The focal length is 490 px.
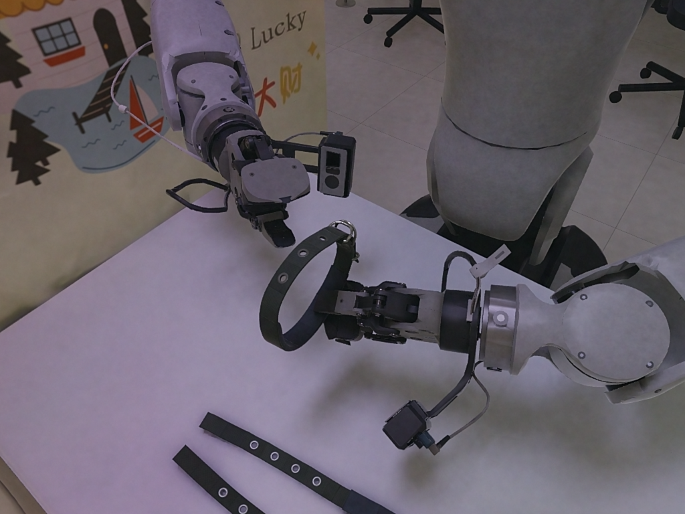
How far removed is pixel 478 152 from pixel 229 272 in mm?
397

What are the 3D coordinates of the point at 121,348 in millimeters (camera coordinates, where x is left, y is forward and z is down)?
(287, 632, 119)

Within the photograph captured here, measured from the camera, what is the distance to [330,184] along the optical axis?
552 mm

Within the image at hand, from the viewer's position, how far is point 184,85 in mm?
554

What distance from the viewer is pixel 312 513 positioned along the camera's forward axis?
0.50 m

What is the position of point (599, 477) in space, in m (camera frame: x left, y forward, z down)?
(-0.275, 0.522, 0.237)

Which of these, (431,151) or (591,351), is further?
(431,151)

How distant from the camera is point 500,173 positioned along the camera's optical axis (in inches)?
26.45

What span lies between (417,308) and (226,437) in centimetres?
27.5

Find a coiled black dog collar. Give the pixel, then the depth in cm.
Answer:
(341, 270), 48.4 cm

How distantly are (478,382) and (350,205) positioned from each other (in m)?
0.43

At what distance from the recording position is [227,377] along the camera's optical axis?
1.979 ft

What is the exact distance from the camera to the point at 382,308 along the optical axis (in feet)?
1.40

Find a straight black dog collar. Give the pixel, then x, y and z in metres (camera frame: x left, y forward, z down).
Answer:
[199, 470], at (0.152, 0.514, 0.226)

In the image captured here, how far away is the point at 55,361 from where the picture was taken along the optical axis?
0.62 m

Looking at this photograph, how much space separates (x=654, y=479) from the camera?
0.52 meters

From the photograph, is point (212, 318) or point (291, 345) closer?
point (291, 345)

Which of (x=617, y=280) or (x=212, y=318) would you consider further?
(x=212, y=318)

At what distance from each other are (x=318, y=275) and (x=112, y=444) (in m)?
0.34
